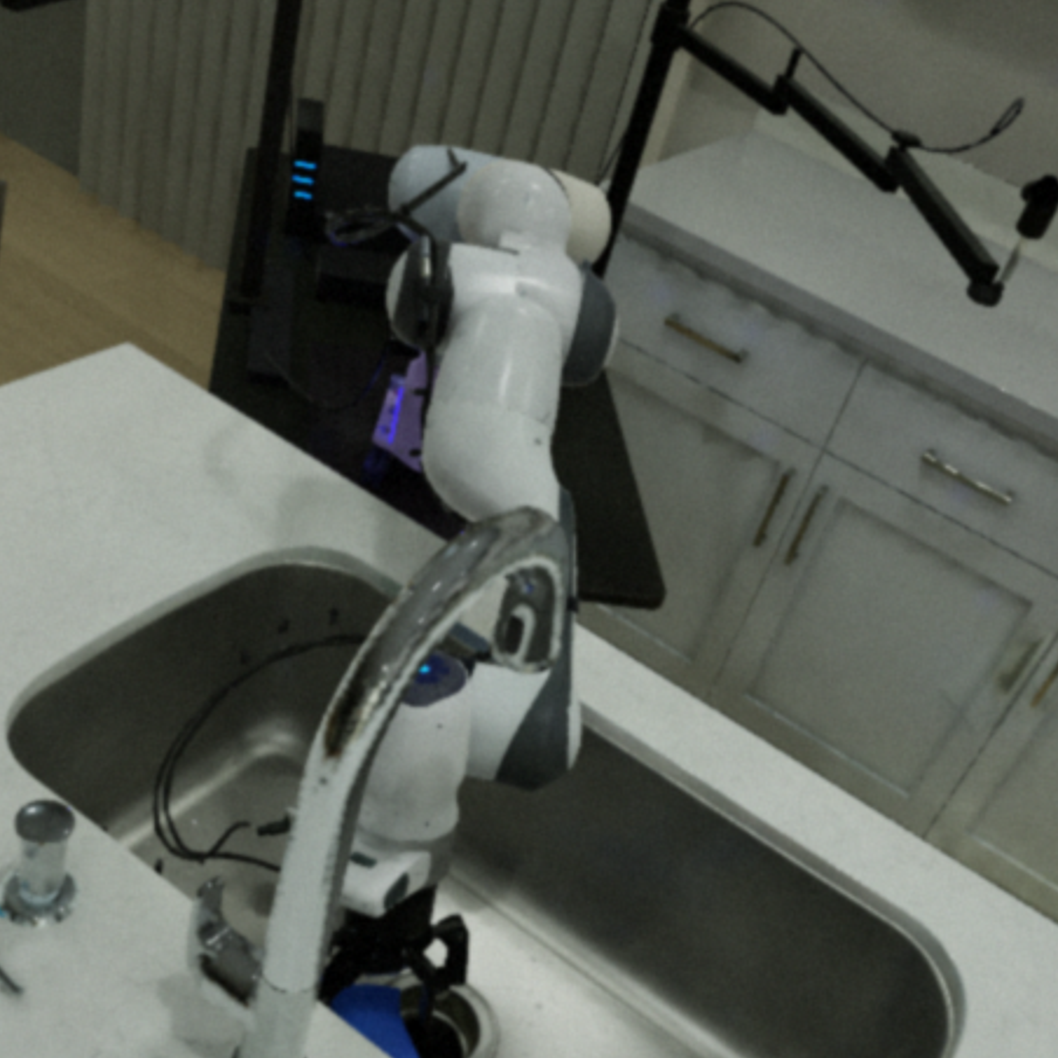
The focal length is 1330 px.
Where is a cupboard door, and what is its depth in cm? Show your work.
Location: (900, 607)
Edge pixels: (763, 583), (1003, 714)
Apparent span = sqrt((1003 - 763)^2 + (714 - 583)^2) = 273 px
Physical span ≈ 47.0 cm
Distance = focal length * physical span / apparent span = 1330 * 47.0 / 273 = 229.0 cm
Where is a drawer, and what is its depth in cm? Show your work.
Location: (1012, 495)
Edge pixels: (958, 521), (1005, 430)
Apparent span = sqrt((1005 - 958)^2 + (521 - 430)^2) = 102 px
Physical span ≈ 16.8 cm
Distance = focal length * physical span / apparent span = 1330 * 16.8 / 102 = 219.1 cm
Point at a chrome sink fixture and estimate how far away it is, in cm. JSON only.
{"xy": [47, 907], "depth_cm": 90.5}
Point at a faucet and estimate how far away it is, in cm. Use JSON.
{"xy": [328, 804], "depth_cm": 68.0}
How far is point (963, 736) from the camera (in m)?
2.329
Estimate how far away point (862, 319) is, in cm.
209.3
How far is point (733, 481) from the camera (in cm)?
237.3
